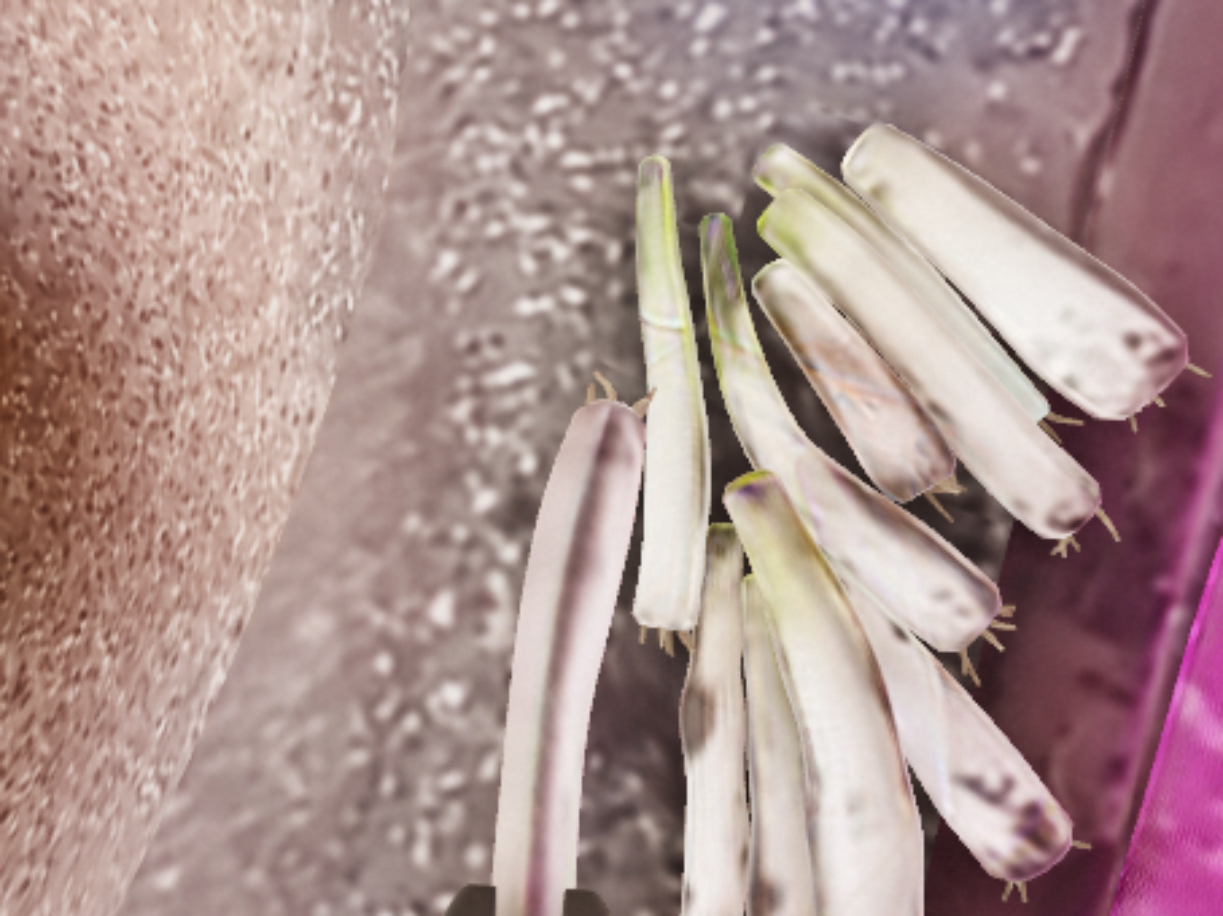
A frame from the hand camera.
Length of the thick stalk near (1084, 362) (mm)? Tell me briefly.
Roughly 57 mm.
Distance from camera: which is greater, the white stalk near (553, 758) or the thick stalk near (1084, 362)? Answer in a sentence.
The farther one is the thick stalk.
